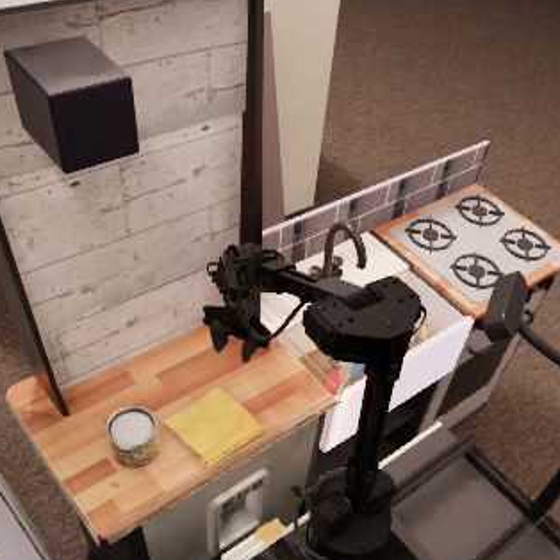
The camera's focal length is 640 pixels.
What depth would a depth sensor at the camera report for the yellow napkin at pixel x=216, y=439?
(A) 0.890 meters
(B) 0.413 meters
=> A
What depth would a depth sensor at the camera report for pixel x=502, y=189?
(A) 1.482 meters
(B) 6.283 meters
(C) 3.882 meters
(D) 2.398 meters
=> D
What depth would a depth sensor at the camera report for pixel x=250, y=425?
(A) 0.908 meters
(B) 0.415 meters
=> A
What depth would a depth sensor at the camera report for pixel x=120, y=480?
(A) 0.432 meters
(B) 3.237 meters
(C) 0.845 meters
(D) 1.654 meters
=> C
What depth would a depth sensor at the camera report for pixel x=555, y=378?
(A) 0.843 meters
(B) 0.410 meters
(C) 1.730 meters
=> C
